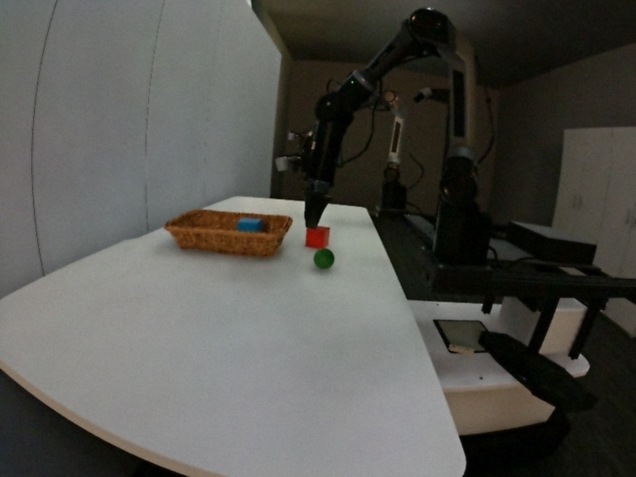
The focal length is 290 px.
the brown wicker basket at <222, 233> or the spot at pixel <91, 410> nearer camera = the spot at pixel <91, 410>
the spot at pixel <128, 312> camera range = 364 millimetres
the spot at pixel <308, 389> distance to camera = 277 millimetres
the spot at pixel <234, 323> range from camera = 385 millimetres
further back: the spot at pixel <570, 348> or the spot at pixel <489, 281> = the spot at pixel <570, 348>
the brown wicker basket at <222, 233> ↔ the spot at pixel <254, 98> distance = 1333 millimetres
